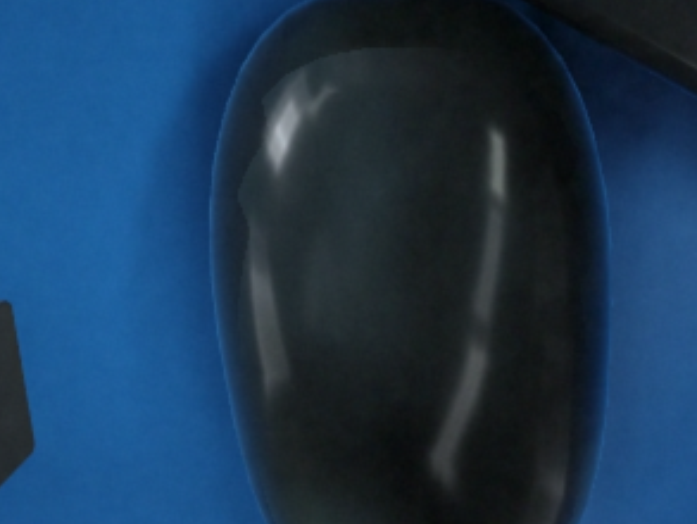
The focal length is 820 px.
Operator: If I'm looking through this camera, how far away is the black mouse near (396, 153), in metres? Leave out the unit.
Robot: 0.09
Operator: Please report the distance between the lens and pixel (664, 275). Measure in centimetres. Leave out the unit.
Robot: 13
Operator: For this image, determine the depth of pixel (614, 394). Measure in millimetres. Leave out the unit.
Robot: 145
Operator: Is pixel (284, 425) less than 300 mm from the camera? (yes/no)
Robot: Yes.
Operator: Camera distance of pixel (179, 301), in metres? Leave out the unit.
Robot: 0.14
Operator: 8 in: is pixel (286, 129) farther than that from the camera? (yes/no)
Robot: No.
